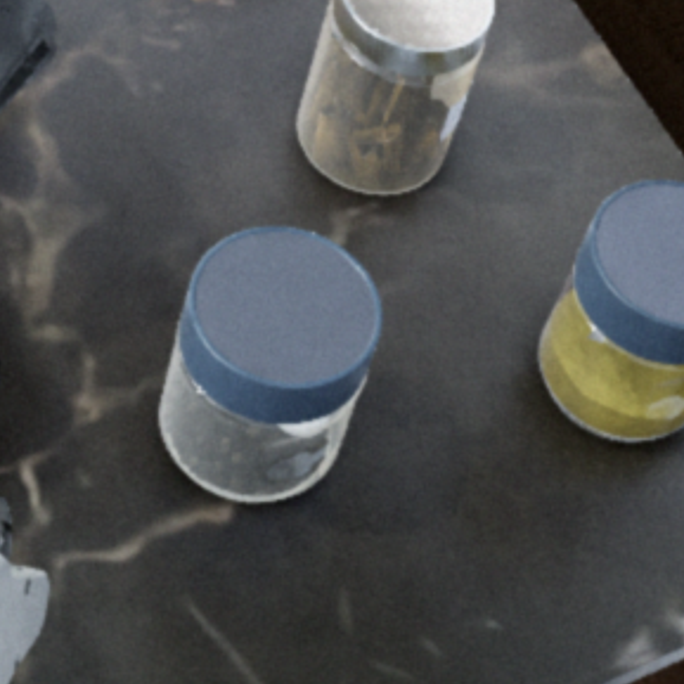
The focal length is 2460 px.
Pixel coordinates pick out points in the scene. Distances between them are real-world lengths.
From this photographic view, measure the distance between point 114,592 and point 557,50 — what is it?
41.9cm

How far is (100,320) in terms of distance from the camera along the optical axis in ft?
3.881

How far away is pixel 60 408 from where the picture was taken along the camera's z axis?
3.779 ft

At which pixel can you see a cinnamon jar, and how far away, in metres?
(396, 138), 1.217 metres

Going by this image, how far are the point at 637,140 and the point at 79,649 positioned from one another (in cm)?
42.9

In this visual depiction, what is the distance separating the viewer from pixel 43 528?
1115mm

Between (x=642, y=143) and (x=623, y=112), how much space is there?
0.072 feet

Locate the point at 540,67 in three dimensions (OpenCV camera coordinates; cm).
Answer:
(10.8, -14.9, 132.9)

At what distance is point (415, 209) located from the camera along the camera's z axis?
1.257m

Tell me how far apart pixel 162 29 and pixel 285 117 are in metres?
0.083

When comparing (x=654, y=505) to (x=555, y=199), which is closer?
(x=654, y=505)

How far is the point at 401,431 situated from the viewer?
1180mm

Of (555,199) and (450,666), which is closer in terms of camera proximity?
(450,666)

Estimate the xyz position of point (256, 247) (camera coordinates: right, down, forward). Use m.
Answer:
(-0.038, -0.042, 1.092)

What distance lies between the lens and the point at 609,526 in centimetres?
117.3

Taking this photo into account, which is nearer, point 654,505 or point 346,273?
point 346,273

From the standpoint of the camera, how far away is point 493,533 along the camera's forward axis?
1.158m

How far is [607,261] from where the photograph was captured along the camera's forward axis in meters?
1.125
